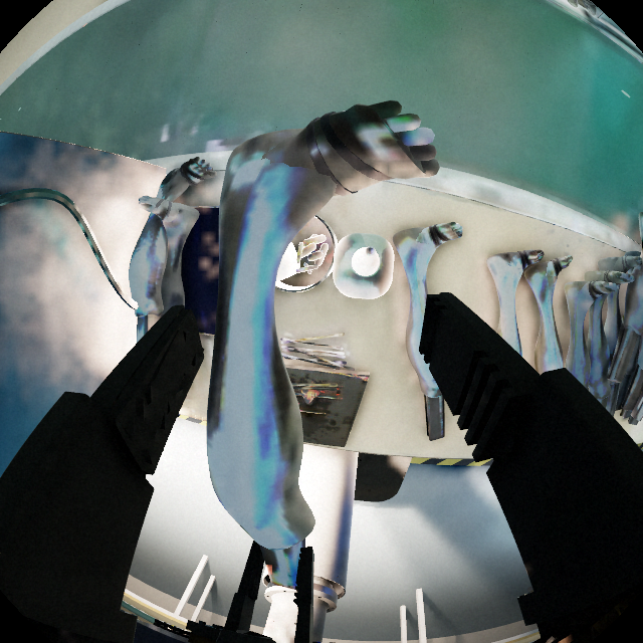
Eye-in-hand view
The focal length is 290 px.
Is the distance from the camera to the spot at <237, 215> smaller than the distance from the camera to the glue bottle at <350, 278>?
Yes.
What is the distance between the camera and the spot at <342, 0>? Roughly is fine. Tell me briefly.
Its depth is about 22 cm.
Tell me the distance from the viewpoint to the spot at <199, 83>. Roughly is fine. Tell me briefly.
27 cm or so.
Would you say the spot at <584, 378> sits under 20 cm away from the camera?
No.
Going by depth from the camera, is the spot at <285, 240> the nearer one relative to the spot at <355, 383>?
Yes.
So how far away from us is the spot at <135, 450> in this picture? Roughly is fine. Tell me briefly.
Approximately 4 cm.
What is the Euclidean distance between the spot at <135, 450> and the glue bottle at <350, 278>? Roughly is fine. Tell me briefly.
Roughly 22 cm.
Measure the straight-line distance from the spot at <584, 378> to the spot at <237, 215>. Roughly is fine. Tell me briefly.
Looks like 42 cm.
